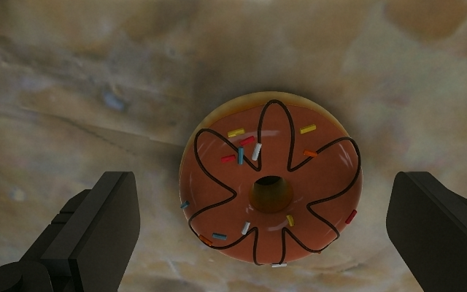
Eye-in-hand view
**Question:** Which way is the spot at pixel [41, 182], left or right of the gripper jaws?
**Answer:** Relative to the end effector, the spot at pixel [41, 182] falls on the left.

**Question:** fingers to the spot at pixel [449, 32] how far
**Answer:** The separation between the fingertips and the spot at pixel [449, 32] measures 7.3 centimetres.

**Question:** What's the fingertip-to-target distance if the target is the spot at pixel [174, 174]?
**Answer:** Measured at the fingertips, my distance to the spot at pixel [174, 174] is 3.5 centimetres.

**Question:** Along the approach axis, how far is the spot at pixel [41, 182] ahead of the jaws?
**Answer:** Measured along the approach axis, the fingertips are short of the spot at pixel [41, 182] by 1.8 centimetres.

